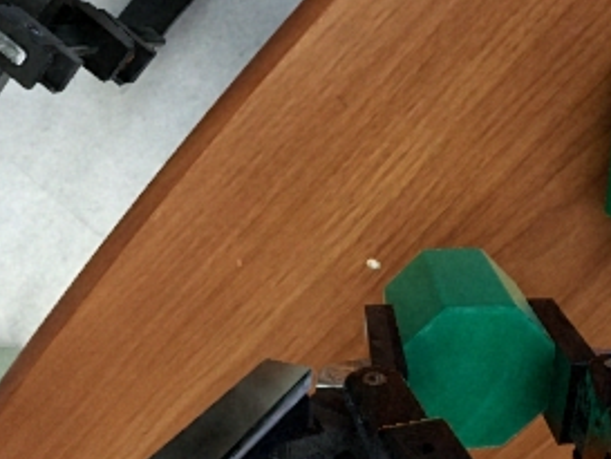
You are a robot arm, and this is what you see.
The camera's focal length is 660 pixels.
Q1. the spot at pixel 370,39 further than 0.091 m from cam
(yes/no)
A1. Yes

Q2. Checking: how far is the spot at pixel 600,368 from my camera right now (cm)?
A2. 11.9 cm

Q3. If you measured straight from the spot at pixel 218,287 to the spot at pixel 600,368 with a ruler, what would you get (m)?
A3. 0.151 m

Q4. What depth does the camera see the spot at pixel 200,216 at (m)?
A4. 0.233 m

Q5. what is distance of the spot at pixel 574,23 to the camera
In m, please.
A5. 0.211 m

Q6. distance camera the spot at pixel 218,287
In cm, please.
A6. 24.1 cm

